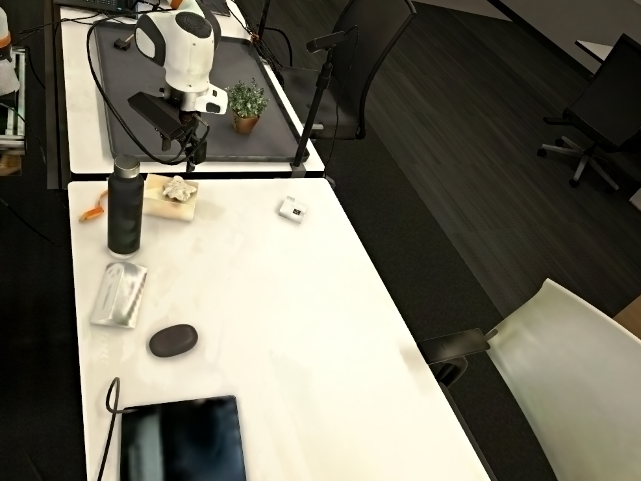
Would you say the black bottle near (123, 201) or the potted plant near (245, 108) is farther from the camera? the potted plant
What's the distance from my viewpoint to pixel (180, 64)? approx. 93 centimeters
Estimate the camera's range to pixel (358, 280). approx. 134 centimeters
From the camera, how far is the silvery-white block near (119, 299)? approx. 104 centimeters
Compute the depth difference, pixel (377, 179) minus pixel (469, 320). approx. 58 centimeters
